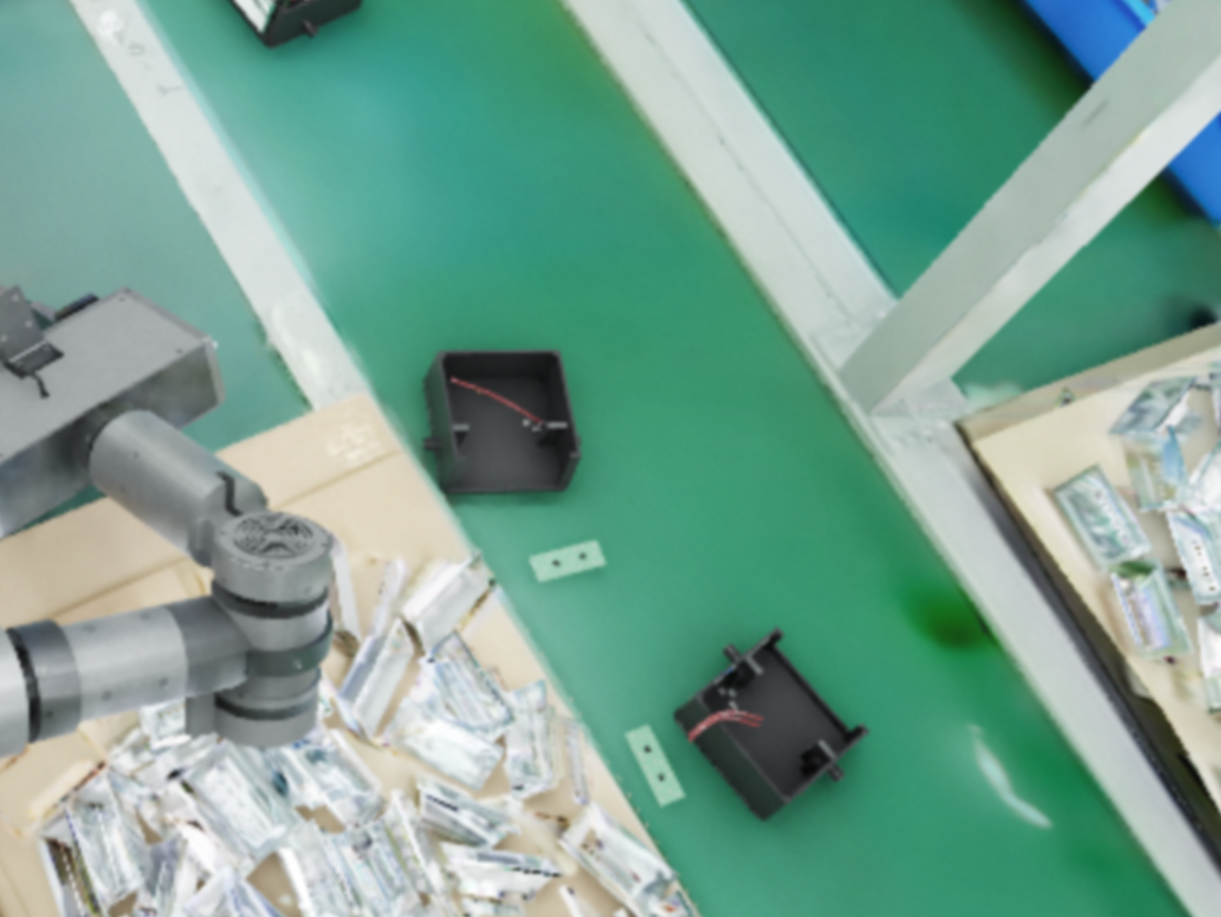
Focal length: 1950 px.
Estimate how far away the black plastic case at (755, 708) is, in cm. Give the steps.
Physical size: about 8.3 cm
Edges: (722, 671), (815, 777)
Size in pixels = sqrt((815 - 722)^2 + (777 - 671)^2) = 141 px
Depth = focal length * physical size / size in pixels = 1950 * 8.3 / 141 = 114.8 cm
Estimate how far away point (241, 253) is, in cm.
124.7
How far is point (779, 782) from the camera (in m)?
1.159
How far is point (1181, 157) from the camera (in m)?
1.452
